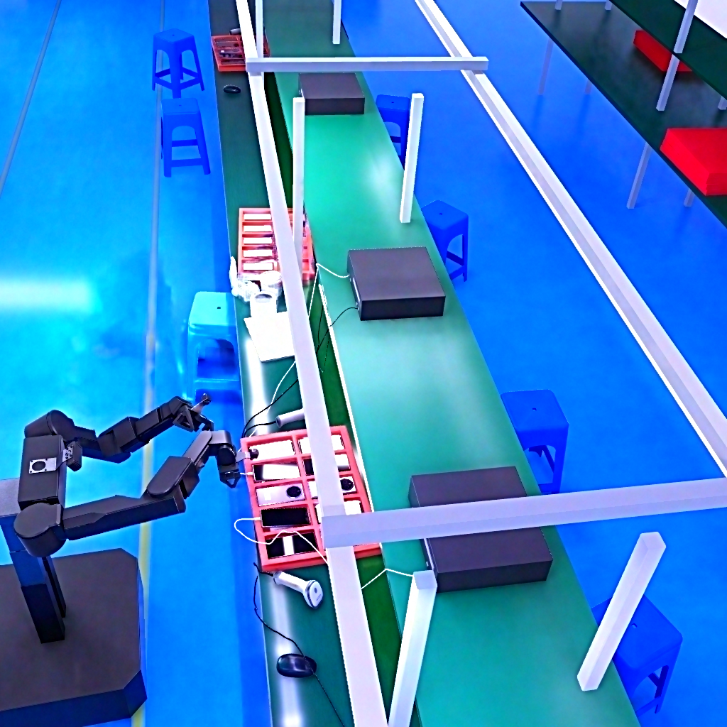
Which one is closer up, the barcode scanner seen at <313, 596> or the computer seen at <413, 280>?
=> The barcode scanner
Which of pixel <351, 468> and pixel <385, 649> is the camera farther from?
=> Pixel <351, 468>
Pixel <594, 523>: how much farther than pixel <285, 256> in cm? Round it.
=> 181 cm
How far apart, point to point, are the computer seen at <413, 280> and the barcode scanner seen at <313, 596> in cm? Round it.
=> 115 cm
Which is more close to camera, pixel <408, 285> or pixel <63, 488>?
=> Pixel <63, 488>
